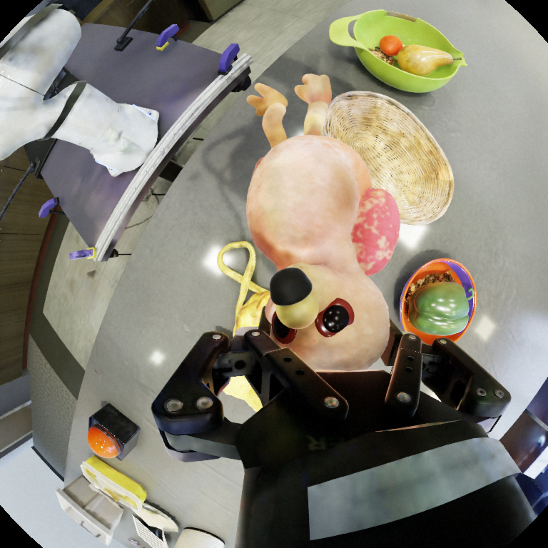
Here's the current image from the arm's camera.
Depth comparison of the spot at pixel x=258, y=215 and the green produce at pixel x=447, y=318: the farther is the green produce at pixel x=447, y=318.
From the viewpoint of this photo, the green bowl at pixel x=379, y=19 is 9.8 inches away.
Along the camera's viewing axis, the yellow pear at pixel x=417, y=62 is 10.1 inches out.
Of the two, the plush toy at pixel x=331, y=200 and the gray storage bin at pixel x=119, y=507, the one nearest the camera is the plush toy.
The estimated depth of the black box at pixel x=103, y=437 from the camera is 14.6 inches.
Measured in 3D, the distance from the gray storage bin at pixel x=119, y=507 to the green produce at pixel x=447, y=318 is 50.0 inches.
